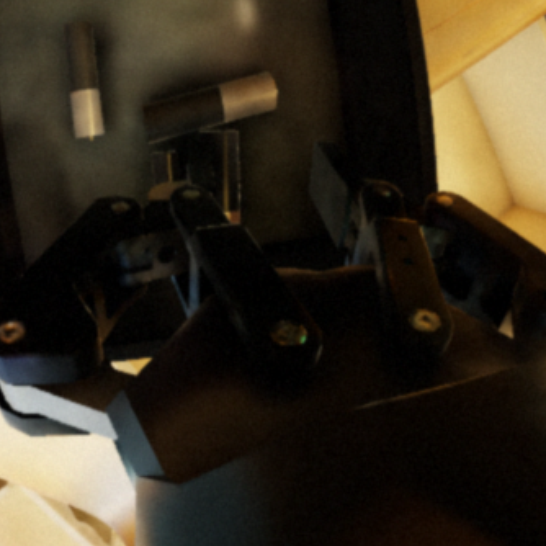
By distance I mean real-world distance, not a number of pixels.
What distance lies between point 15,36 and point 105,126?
0.167 feet

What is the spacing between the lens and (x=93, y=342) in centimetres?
8.0

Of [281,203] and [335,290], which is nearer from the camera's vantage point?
[335,290]

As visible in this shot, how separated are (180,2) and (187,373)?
0.14m

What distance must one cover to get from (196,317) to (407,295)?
0.134 ft

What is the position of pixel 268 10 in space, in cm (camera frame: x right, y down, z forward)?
(0.1, -9.8, 16.5)

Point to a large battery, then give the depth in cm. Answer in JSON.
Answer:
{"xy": [228, 108], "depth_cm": 16.0}

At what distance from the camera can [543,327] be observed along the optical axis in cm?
9.8

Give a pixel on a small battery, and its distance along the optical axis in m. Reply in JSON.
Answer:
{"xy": [89, 121], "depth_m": 0.155}

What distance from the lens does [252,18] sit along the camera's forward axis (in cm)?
16.5

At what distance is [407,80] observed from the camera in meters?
0.14

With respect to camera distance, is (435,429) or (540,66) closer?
(435,429)

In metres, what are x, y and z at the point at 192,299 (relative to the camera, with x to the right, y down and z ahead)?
(-0.019, 0.007, 0.115)

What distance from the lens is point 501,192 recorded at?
397 millimetres

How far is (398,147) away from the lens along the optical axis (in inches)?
6.17

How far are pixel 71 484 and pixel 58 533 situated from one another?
53.7 centimetres

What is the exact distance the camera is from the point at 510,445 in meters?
0.04

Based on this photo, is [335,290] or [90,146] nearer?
[335,290]

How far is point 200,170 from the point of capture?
0.14 meters
